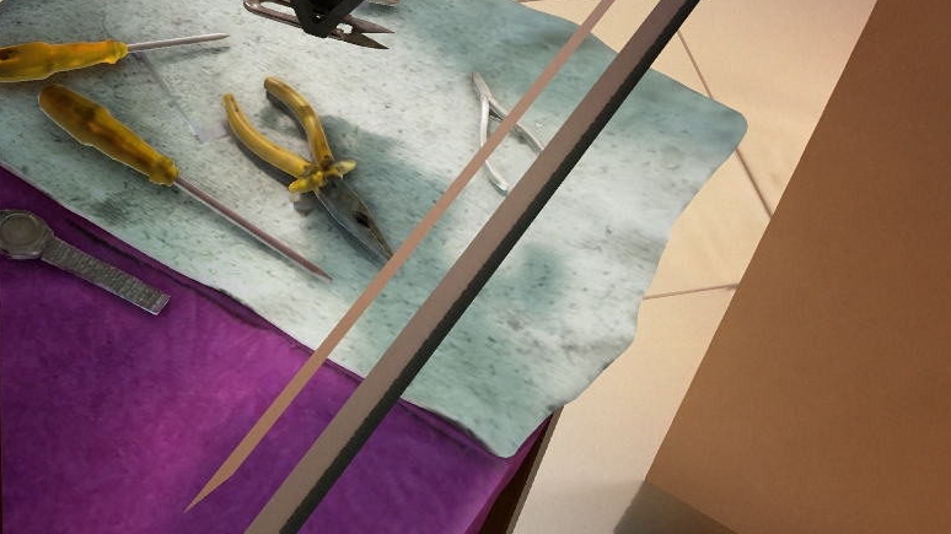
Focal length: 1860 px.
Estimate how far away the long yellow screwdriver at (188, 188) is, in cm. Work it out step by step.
Physical size ≈ 21.6 cm
Edges: (40, 90), (330, 283)
Size in pixels = √((330 - 40)² + (283 - 90)²) = 348 px
Depth = focal length · physical size / size in pixels = 1860 · 21.6 / 348 = 115.4 cm
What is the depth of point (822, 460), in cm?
176.3
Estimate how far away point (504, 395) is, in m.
1.07
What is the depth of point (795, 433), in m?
1.76
